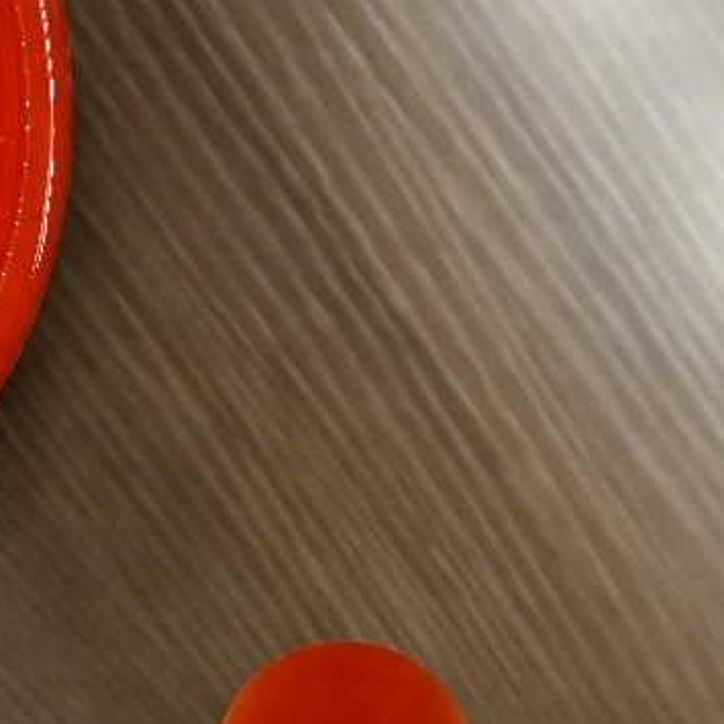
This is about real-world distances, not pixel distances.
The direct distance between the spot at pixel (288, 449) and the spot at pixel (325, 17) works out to 3in.
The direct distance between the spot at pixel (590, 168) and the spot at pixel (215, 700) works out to 5in.
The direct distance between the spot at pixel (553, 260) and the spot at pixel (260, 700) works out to 4in.
